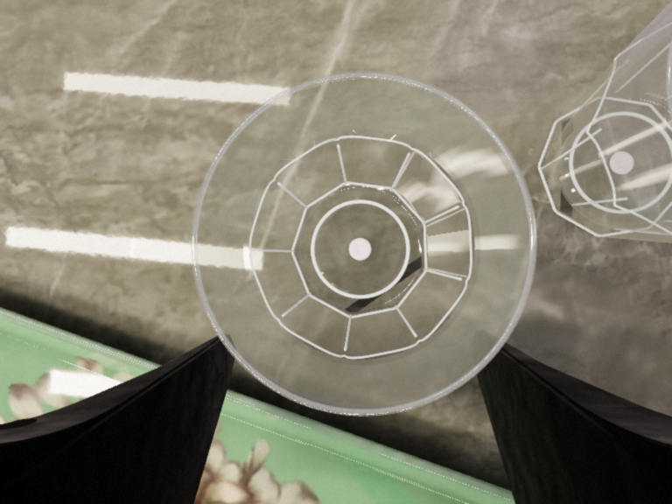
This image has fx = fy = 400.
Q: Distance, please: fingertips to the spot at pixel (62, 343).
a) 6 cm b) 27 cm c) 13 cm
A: c
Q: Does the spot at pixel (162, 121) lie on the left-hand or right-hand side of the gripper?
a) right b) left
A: b
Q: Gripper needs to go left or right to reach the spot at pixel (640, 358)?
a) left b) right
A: b
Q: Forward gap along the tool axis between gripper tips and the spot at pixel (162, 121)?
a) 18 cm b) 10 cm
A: b
